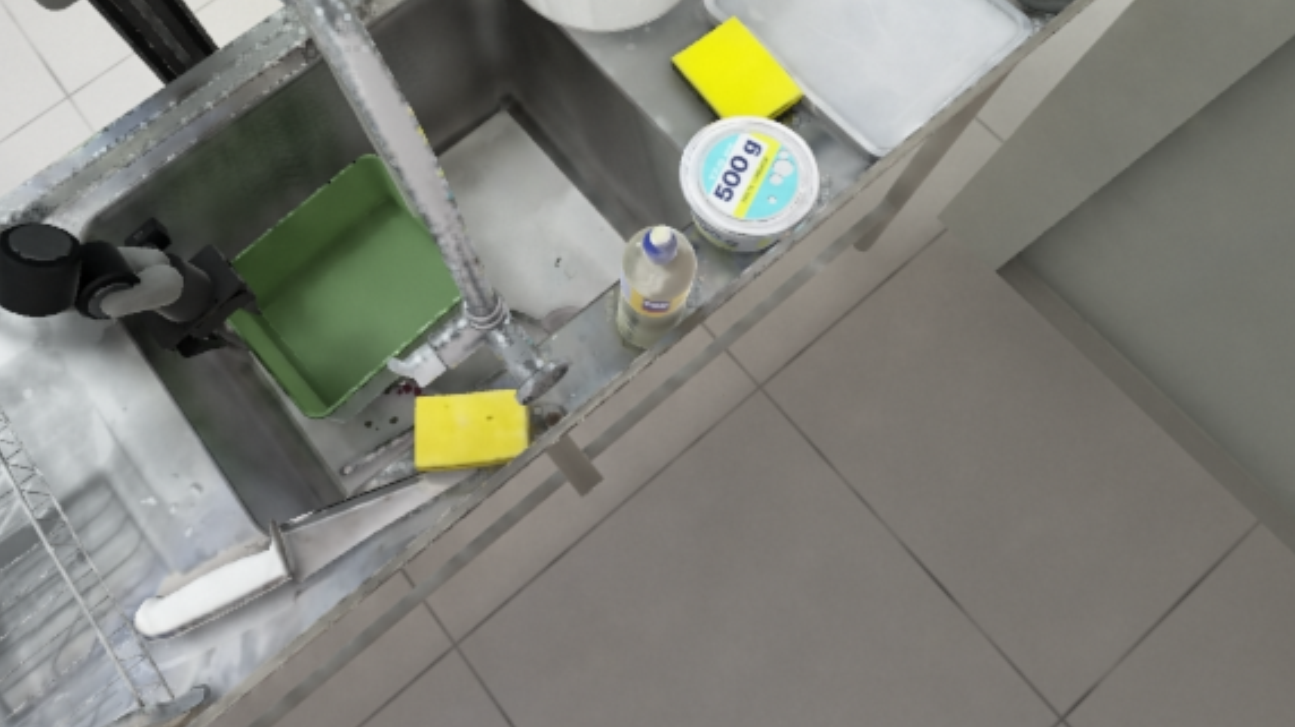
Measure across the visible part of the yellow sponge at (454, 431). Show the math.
True span ≈ 10.4 cm
Edges: (414, 435), (527, 425)
Span in pixels = sqrt((527 - 414)^2 + (435 - 425)^2) = 113 px
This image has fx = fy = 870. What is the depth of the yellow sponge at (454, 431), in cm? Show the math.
Distance = focal length * true span / span in pixels = 870 * 10.4 / 113 = 80.1 cm
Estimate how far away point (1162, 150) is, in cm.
125.4
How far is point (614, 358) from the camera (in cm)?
83.4
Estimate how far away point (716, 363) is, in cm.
174.0
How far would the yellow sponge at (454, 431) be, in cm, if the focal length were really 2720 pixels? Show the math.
Distance = focal length * true span / span in pixels = 2720 * 10.4 / 113 = 250.3 cm
